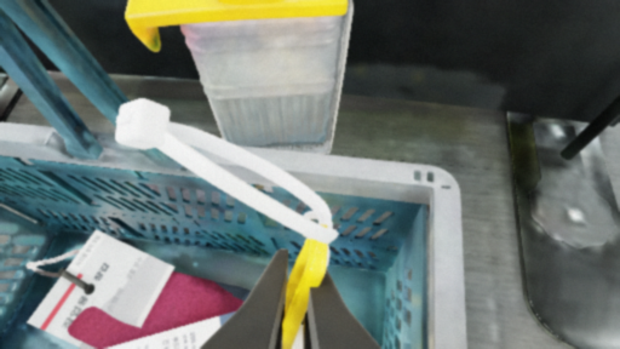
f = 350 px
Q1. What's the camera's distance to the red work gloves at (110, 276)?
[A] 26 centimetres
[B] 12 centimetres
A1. [A] 26 centimetres

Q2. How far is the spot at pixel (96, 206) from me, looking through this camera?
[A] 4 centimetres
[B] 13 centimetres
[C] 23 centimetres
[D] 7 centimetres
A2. [C] 23 centimetres

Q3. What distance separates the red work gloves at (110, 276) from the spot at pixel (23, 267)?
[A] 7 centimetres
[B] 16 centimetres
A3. [A] 7 centimetres

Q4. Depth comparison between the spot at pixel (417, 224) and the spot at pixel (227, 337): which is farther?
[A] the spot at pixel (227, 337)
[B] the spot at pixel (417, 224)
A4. [B] the spot at pixel (417, 224)

